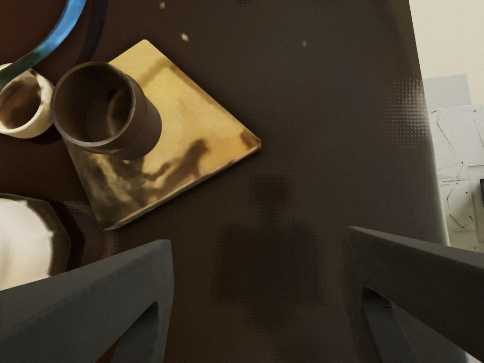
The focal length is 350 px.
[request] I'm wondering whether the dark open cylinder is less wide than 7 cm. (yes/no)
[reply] yes
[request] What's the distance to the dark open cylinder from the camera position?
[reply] 14.6 cm
